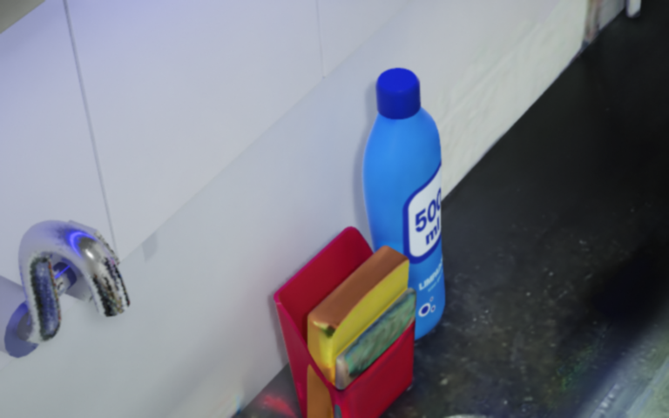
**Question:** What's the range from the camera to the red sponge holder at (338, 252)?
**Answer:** 109.4 centimeters

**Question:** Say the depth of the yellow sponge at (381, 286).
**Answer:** 105.9 centimeters

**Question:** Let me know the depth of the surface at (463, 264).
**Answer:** 122.5 centimeters

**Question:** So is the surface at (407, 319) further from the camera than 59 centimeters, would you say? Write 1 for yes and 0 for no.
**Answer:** 1

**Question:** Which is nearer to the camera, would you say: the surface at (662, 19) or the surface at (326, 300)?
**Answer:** the surface at (326, 300)

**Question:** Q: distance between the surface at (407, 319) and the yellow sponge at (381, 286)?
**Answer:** 4.6 centimeters

